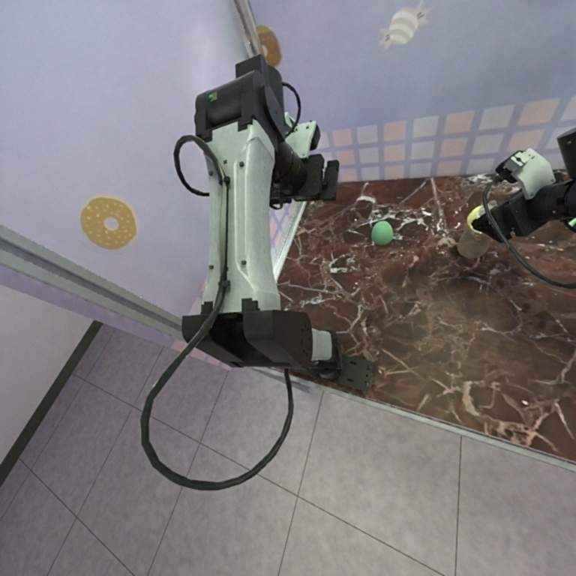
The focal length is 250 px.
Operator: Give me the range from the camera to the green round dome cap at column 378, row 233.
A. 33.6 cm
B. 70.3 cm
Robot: B. 70.3 cm
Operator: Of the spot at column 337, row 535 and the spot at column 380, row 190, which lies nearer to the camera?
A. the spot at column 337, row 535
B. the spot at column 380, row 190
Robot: B. the spot at column 380, row 190
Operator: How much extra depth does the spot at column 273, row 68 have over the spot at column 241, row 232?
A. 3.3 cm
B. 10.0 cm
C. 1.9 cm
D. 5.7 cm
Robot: B. 10.0 cm
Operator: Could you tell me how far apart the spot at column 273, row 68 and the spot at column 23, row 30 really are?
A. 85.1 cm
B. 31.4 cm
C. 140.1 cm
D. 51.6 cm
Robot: B. 31.4 cm
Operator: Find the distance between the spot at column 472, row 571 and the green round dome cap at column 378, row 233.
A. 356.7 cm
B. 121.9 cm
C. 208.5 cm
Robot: B. 121.9 cm
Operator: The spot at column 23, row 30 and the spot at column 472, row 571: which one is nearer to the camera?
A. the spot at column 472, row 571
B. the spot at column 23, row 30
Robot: B. the spot at column 23, row 30
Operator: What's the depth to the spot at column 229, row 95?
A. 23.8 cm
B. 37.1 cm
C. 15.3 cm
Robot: A. 23.8 cm
